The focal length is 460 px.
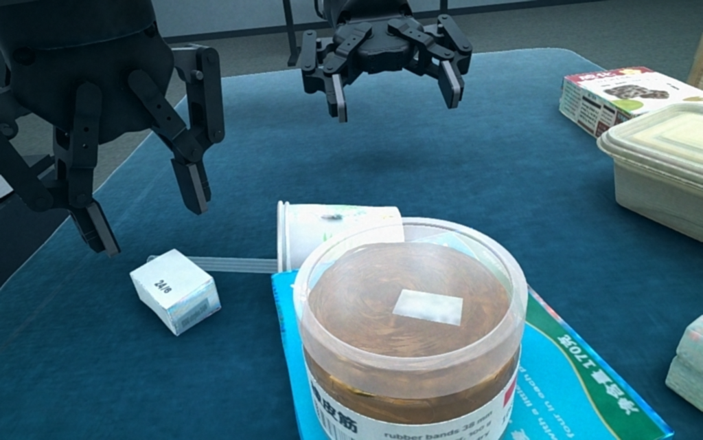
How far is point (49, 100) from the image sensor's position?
0.755ft

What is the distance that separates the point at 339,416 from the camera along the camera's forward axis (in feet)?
0.523

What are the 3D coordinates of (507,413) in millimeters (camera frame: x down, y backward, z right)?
(71, -169, 57)

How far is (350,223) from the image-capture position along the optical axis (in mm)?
308

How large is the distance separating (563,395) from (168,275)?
0.255 m

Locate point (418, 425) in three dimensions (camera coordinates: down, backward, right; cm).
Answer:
(6.5, -14.6, 2.1)

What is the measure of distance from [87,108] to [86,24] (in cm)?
4.4

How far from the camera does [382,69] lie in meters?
0.413

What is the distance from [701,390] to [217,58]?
320mm

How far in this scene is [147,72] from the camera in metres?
0.259

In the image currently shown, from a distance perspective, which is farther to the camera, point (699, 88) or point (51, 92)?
point (699, 88)

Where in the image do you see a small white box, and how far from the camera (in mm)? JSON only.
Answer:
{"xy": [178, 291], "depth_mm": 309}

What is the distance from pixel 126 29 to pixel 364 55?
0.721ft

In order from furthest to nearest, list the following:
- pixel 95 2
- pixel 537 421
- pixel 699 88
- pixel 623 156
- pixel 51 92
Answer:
pixel 699 88 > pixel 623 156 > pixel 51 92 > pixel 95 2 > pixel 537 421

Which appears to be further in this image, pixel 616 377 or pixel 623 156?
pixel 623 156

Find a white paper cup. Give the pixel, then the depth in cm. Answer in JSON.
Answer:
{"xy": [281, 262], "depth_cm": 29.1}

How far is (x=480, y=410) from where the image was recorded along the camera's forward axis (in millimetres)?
149

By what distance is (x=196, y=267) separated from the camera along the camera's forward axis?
32.8 centimetres

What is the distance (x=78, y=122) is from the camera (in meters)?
0.237
